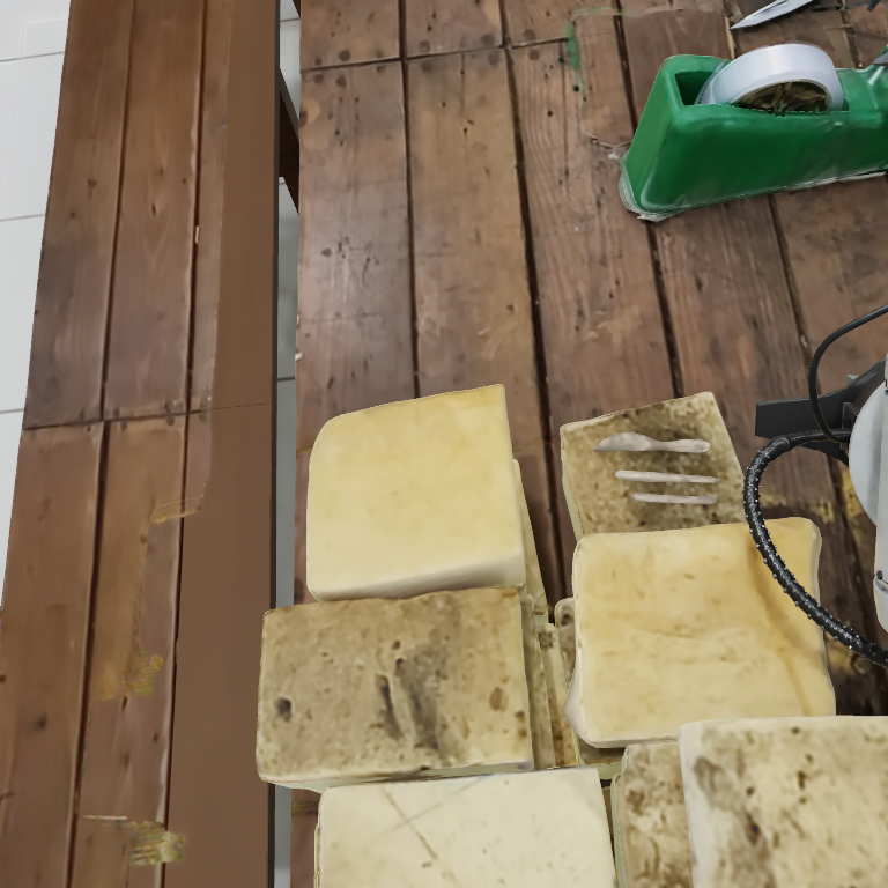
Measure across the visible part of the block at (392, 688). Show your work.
Actual span ≈ 14.0 cm
Edges: (257, 700), (526, 677)
Span in pixels = √((526 − 257)² + (700 − 677)²) = 270 px
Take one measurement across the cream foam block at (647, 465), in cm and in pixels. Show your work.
Actual span ≈ 10.3 cm
Edges: (563, 474), (736, 456)
Span in pixels = √((736 − 563)² + (474 − 456)²) = 174 px
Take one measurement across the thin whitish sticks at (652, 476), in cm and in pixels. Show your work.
Actual span ≈ 6.1 cm
Edges: (615, 475), (720, 480)
Span in pixels = √((720 − 615)² + (480 − 475)²) = 105 px
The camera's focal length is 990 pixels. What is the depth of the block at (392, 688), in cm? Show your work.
Distance from the camera = focal length × actual span ÷ span in pixels = 990 × 14.0 ÷ 270 = 51.3 cm
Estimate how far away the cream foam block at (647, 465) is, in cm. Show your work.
Distance from the camera = focal length × actual span ÷ span in pixels = 990 × 10.3 ÷ 174 = 58.6 cm
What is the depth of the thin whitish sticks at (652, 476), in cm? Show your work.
Distance from the camera = focal length × actual span ÷ span in pixels = 990 × 6.1 ÷ 105 = 57.5 cm
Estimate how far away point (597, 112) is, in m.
0.83
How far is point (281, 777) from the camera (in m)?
0.50
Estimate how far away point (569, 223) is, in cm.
78.7
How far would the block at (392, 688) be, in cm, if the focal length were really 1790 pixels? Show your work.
Distance from the camera = focal length × actual span ÷ span in pixels = 1790 × 14.0 ÷ 270 = 92.8 cm
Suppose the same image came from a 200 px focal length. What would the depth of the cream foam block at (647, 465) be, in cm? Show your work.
Distance from the camera = focal length × actual span ÷ span in pixels = 200 × 10.3 ÷ 174 = 11.8 cm
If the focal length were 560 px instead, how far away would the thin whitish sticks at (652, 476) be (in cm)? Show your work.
Distance from the camera = focal length × actual span ÷ span in pixels = 560 × 6.1 ÷ 105 = 32.5 cm
